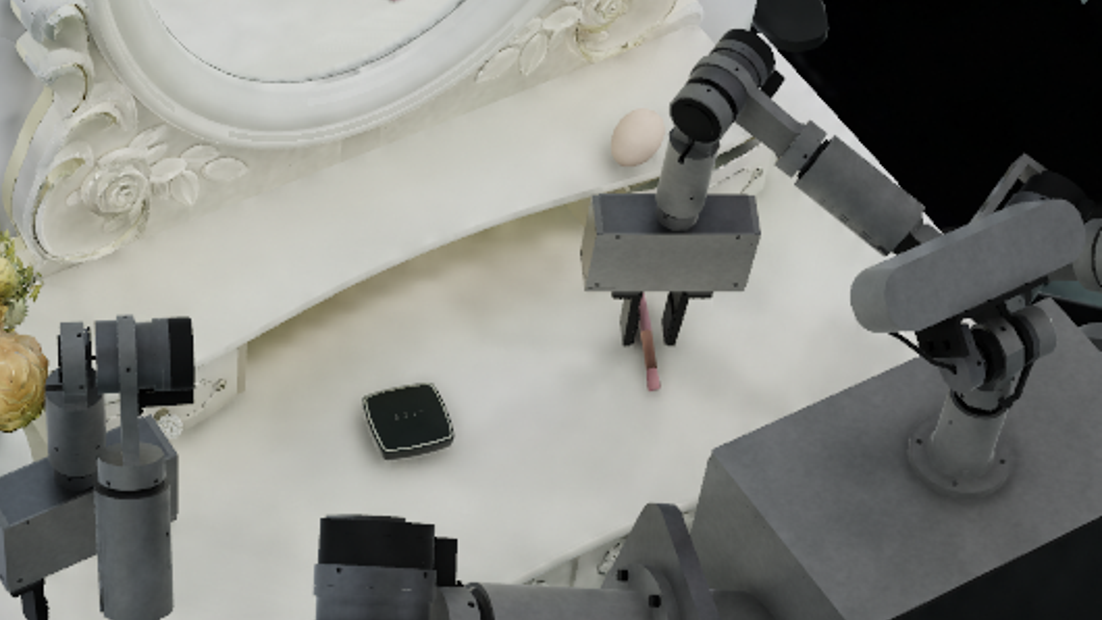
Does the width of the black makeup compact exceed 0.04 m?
Yes
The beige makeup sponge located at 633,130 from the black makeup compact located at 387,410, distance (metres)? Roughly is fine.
0.3
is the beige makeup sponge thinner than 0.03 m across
No
